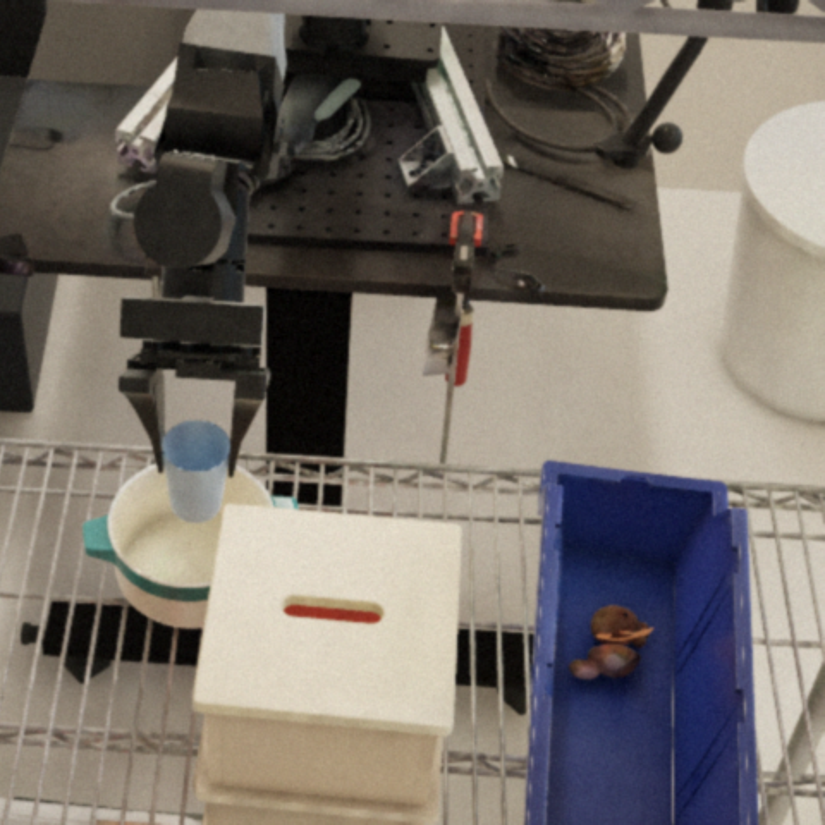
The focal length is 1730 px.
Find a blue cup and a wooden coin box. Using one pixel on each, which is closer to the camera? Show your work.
Blue cup: pixel (201, 468), depth ≈ 128.3 cm
Wooden coin box: pixel (296, 633), depth ≈ 102.1 cm
Depths: 102.1 < 128.3
Answer: wooden coin box
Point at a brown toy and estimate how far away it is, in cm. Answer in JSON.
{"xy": [623, 626], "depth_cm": 126.5}
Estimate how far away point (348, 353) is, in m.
1.680
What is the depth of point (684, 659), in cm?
125.3
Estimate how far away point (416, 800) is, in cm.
105.5
